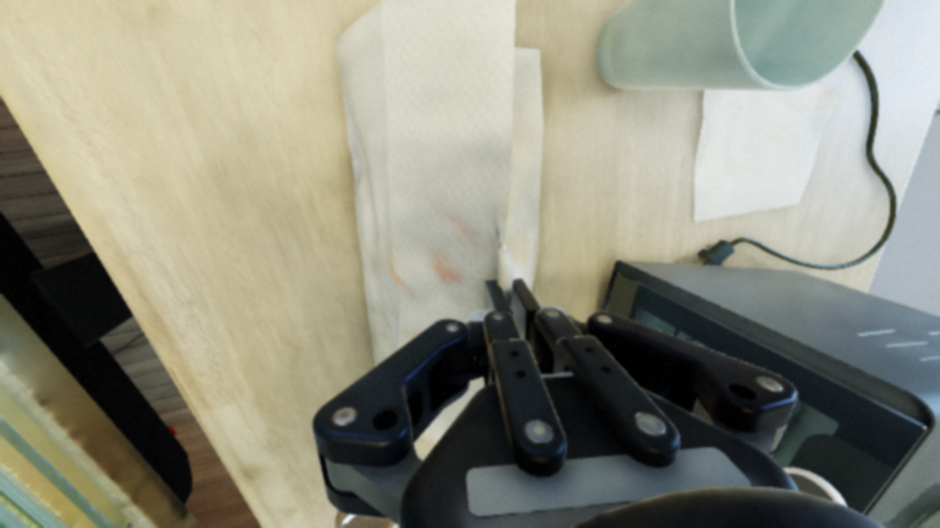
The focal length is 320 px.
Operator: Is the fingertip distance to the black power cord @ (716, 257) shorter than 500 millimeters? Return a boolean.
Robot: True
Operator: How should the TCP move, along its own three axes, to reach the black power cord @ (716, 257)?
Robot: 248 millimeters to the right / 33 millimeters down / 134 millimeters forward
